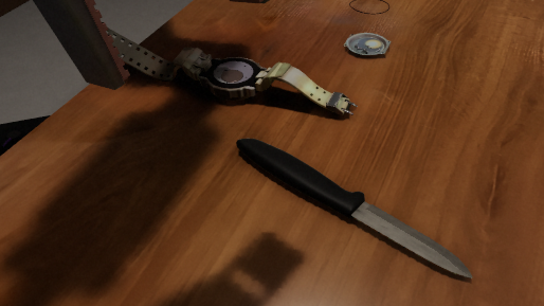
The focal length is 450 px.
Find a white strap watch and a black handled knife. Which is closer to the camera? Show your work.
White strap watch: pixel (228, 85), depth ≈ 39.6 cm
Black handled knife: pixel (307, 177), depth ≈ 33.0 cm
Compare the depths: 33.0 < 39.6
Answer: black handled knife
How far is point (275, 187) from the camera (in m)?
0.34
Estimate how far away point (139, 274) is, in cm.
28.8
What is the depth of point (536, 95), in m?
0.42
